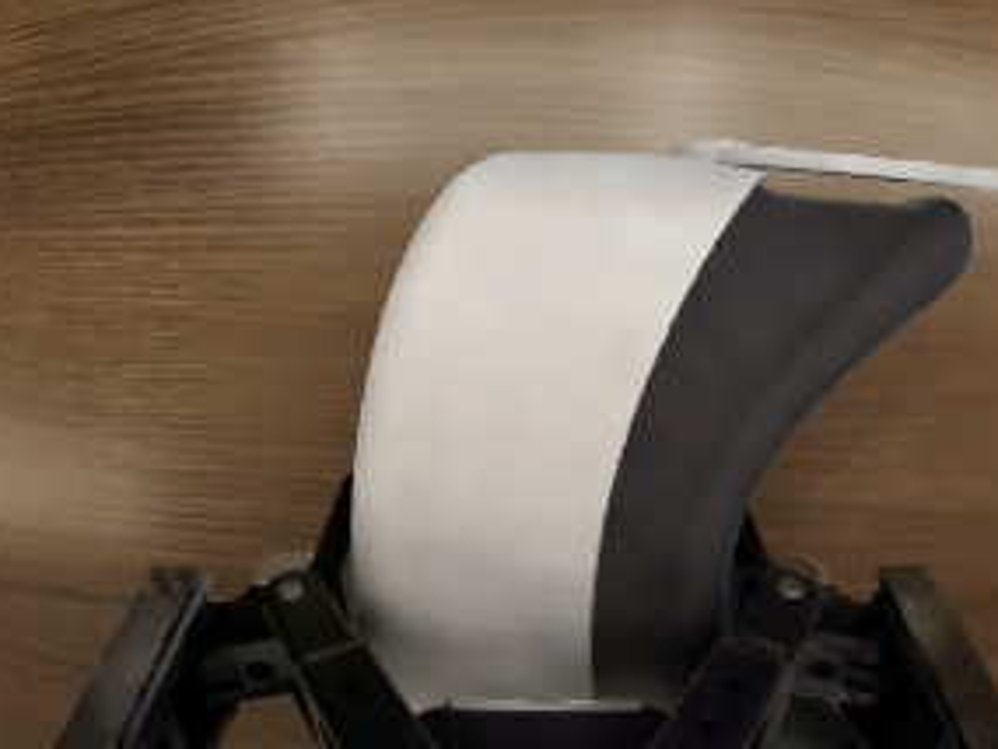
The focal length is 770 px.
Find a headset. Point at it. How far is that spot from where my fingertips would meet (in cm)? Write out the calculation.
Where the fingertips would meet: pixel (537, 486), depth ≈ 18.1 cm
Headset: pixel (719, 306), depth ≈ 13.4 cm
Forward = object depth − fingertip depth = 13.4 − 18.1 = -4.7 cm
Right of the fingertips ≈ 3.2 cm
Down from the fingertips ≈ -3.9 cm
Total distance = √(forward² + right² + down²) = √((-4.7)² + 3.2² + (-3.9)²) = 6.9 cm
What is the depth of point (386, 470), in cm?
13.6
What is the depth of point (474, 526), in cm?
13.3
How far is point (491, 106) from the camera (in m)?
0.24
